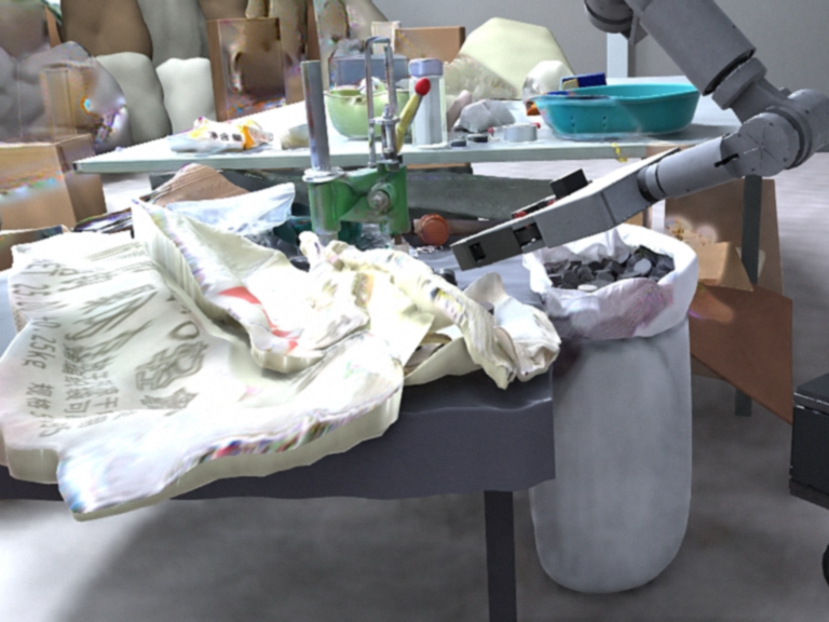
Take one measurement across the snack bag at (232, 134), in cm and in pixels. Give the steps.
Real span ~ 20.5 cm
Edge pixels: (172, 134), (272, 134)
Span in the image = 272 - 172 = 100 px
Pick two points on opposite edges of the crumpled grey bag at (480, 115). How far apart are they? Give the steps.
Real span ~ 11.7 cm
Edge pixels: (458, 123), (507, 108)
Span in the image = sqrt((507 - 458)**2 + (123 - 108)**2) = 51 px
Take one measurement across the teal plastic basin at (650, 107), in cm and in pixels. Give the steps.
Real span ~ 32.8 cm
Edge pixels: (540, 114), (696, 107)
Span in the image = sqrt((696 - 540)**2 + (114 - 107)**2) = 156 px
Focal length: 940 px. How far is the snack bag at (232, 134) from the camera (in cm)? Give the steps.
Depth = focal length * real span / span in the image = 940 * 20.5 / 100 = 192.7 cm
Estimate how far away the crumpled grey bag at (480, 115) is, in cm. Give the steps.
Depth = focal length * real span / span in the image = 940 * 11.7 / 51 = 215.6 cm
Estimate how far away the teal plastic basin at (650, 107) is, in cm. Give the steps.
Depth = focal length * real span / span in the image = 940 * 32.8 / 156 = 197.6 cm
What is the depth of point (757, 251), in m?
2.271
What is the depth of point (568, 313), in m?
1.516
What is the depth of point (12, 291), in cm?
116.0
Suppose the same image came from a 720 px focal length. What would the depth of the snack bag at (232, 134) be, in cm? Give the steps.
Depth = focal length * real span / span in the image = 720 * 20.5 / 100 = 147.6 cm
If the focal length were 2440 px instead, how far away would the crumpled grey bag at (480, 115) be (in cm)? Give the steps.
Depth = focal length * real span / span in the image = 2440 * 11.7 / 51 = 559.8 cm
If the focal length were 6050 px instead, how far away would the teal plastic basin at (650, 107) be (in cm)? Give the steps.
Depth = focal length * real span / span in the image = 6050 * 32.8 / 156 = 1272.1 cm
